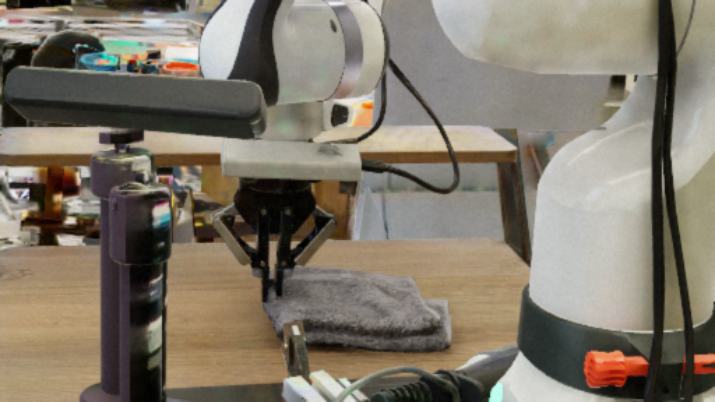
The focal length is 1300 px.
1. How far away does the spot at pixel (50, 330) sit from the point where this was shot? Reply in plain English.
I'd estimate 4.3 ft.
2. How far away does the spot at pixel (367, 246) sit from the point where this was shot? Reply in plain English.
I'd estimate 5.3 ft.
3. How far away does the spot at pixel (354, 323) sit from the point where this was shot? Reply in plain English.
I'd estimate 4.2 ft.
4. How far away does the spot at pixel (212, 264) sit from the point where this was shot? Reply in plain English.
I'd estimate 5.0 ft.
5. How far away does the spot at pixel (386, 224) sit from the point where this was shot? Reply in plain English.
I'd estimate 7.7 ft.
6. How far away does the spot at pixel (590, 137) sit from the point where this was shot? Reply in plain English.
I'd estimate 2.5 ft.
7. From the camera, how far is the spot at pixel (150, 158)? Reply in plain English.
It's roughly 2.8 ft from the lens.
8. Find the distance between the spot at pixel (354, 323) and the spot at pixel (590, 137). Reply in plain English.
About 1.9 ft, straight-line.
